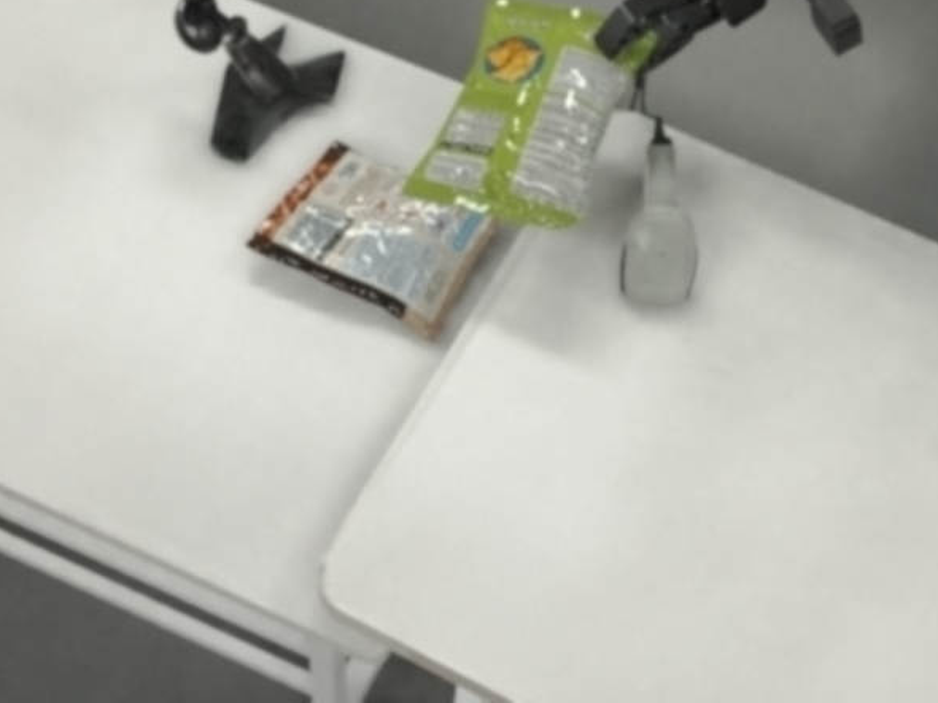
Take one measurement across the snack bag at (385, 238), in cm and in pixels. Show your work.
Actual span ~ 19.4 cm
Opposite edges: (289, 189), (464, 278)
Apparent span = sqrt((464 - 289)**2 + (278 - 189)**2) = 196 px
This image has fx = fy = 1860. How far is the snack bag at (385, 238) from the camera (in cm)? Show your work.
Distance from the camera = focal length * actual span / apparent span = 1860 * 19.4 / 196 = 184.1 cm
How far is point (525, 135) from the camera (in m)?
1.686
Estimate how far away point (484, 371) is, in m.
1.686
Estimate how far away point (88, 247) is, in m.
1.789
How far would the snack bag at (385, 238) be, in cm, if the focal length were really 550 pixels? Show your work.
Distance from the camera = focal length * actual span / apparent span = 550 * 19.4 / 196 = 54.4 cm
